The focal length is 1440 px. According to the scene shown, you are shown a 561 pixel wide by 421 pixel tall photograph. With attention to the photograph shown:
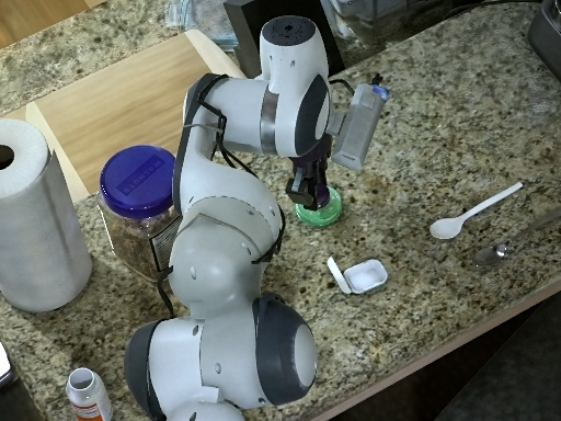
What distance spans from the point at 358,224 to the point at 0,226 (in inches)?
21.24

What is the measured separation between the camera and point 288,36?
6.055 ft

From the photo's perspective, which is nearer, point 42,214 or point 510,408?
point 42,214

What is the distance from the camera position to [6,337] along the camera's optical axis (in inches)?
82.15

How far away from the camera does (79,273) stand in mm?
2094

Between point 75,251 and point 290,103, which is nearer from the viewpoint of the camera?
point 290,103

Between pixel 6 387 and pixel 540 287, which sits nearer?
pixel 540 287

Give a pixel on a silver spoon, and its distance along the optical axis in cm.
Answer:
[488,258], 209.3 cm

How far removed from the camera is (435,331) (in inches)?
80.01

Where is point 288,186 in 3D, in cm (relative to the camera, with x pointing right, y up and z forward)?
(1.2, 3.3, 202.2)

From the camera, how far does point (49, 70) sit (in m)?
2.527

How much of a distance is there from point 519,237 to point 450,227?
0.102 metres

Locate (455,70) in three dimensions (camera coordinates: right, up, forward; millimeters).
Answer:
(280, 224, 2308)

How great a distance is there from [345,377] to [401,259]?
21.1cm

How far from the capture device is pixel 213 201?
1.622 meters

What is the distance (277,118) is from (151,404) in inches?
16.82

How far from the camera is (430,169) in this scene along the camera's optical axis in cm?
219.8

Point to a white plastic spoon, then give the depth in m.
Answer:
[447,228], 2.128 m

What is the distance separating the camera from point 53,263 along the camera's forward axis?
202.6cm
